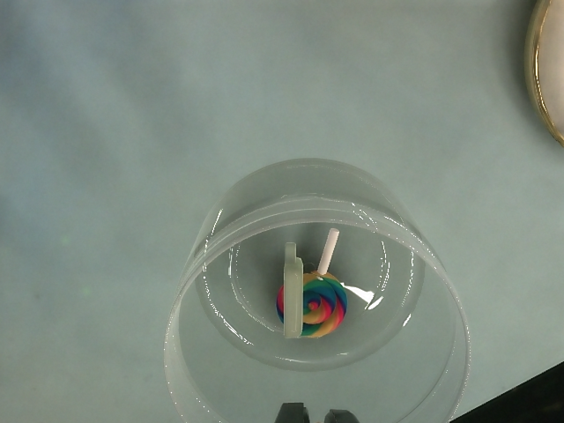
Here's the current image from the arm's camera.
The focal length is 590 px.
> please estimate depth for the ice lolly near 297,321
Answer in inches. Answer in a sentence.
The distance from the camera to the ice lolly near 297,321 is 7.7 in.
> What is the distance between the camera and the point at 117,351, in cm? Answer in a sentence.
In this image, the depth of the point at 117,351 is roughly 22.6 cm.
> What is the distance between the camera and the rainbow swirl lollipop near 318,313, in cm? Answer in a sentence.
From where the picture was taken, the rainbow swirl lollipop near 318,313 is about 21.0 cm away.
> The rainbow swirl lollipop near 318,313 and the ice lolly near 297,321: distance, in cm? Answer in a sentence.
The vector from the rainbow swirl lollipop near 318,313 to the ice lolly near 297,321 has a length of 1.7 cm.
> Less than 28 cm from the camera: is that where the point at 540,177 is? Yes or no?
Yes.
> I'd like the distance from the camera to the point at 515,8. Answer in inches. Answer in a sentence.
Looking through the camera, the point at 515,8 is about 7.4 in away.
